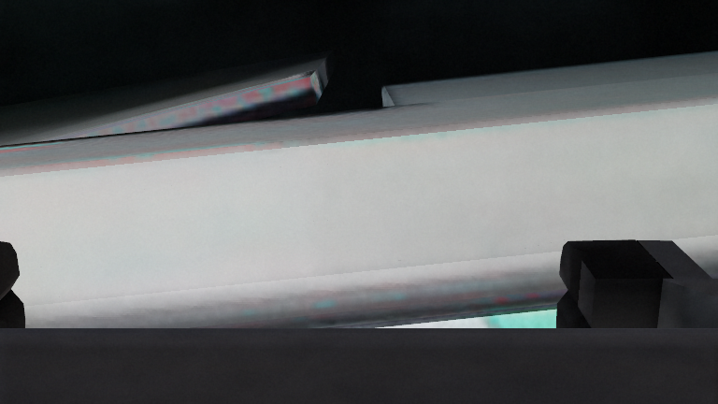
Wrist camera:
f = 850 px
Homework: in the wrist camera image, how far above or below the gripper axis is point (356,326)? 89 millimeters down
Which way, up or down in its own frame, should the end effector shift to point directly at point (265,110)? down
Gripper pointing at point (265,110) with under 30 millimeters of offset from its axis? no
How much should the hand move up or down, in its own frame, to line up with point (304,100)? 37 millimeters down
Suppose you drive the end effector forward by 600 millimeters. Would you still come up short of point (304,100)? no
